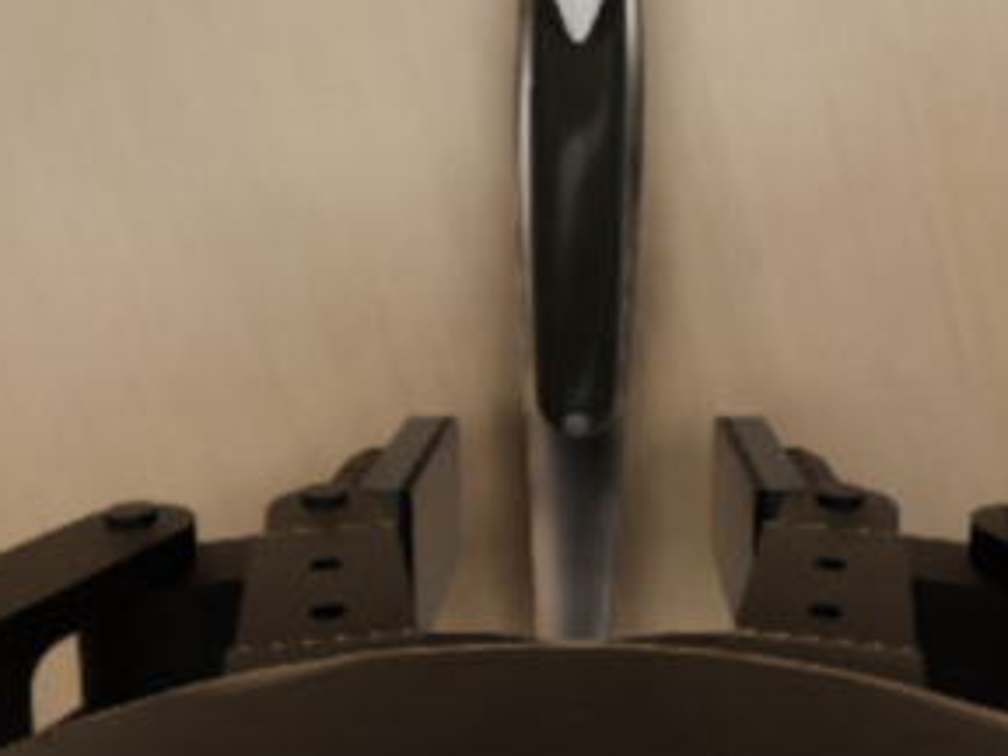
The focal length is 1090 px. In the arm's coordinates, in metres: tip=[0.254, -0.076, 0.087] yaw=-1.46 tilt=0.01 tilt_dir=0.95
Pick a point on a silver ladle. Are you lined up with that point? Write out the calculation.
Silver ladle: at (575, 229)
Where the gripper would land: (588, 451)
Gap right in the picture ~ -0.001 m
Gap up in the picture ~ 0.036 m
Picture right, in the arm's axes = (cos(yaw), sin(yaw)) = (cos(-1.46), sin(-1.46)) = (0.111, -0.994)
Picture up, in the arm's axes = (-sin(yaw), cos(yaw)) = (0.994, 0.111)
Move = gap right * picture right + gap up * picture up = -0.001 * (0.111, -0.994) + 0.036 * (0.994, 0.111) = (0.036, 0.005) m
Target = tip + move = (0.254, -0.076) + (0.036, 0.005) = (0.290, -0.071) m
Length of the move = sqrt(0.036**2 + 0.005**2) = 0.036 m
Lined up (within 0.02 m)? 0.036 >= 0.02, so no
